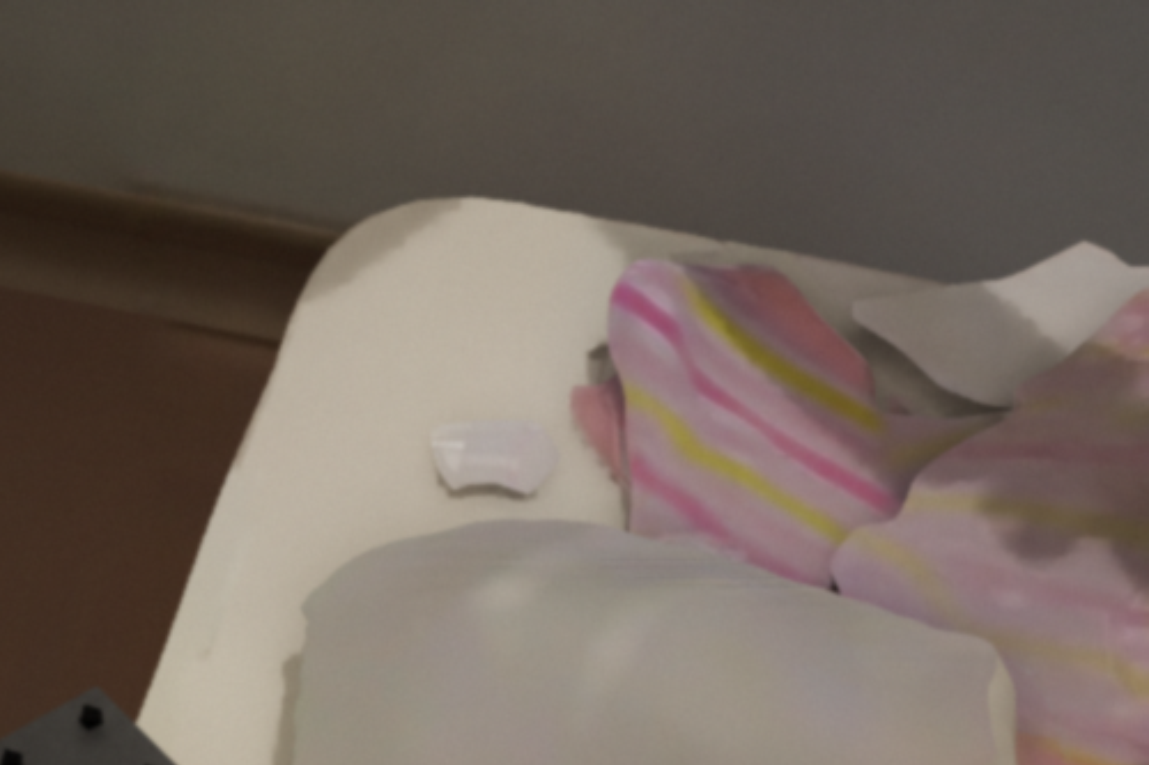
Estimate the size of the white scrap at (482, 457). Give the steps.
Physical span: about 3.3 cm
Edge pixels: (434, 457), (560, 457)
Apparent span = 560 - 434 = 126 px
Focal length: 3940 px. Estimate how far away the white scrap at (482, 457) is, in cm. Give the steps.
Depth = focal length * physical span / apparent span = 3940 * 3.3 / 126 = 103.2 cm
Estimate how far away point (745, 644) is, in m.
0.92
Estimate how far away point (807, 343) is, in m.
1.04
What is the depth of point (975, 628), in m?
0.97
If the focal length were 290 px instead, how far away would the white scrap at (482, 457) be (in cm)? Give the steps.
Depth = focal length * physical span / apparent span = 290 * 3.3 / 126 = 7.6 cm
